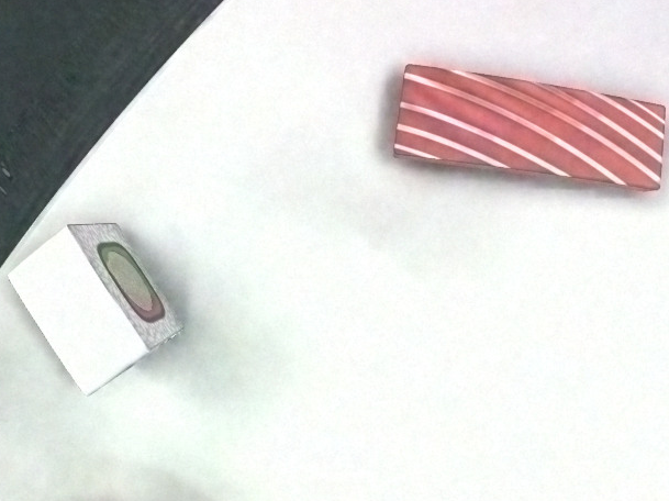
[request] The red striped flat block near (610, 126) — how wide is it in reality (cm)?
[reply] 2.5 cm
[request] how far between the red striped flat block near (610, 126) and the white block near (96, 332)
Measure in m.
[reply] Looks like 0.143 m.
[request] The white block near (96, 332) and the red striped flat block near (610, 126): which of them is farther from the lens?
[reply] That would be the red striped flat block.
